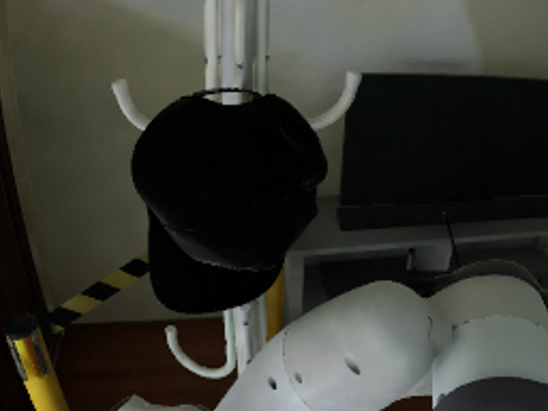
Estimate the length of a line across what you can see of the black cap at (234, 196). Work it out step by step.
Physical size ≈ 18.1 cm
Edges: (148, 212), (323, 180)
Size in pixels = √((323 − 148)² + (212 − 180)²) = 178 px
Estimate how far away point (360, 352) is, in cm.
41.2
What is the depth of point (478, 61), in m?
2.052
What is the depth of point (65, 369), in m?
2.011
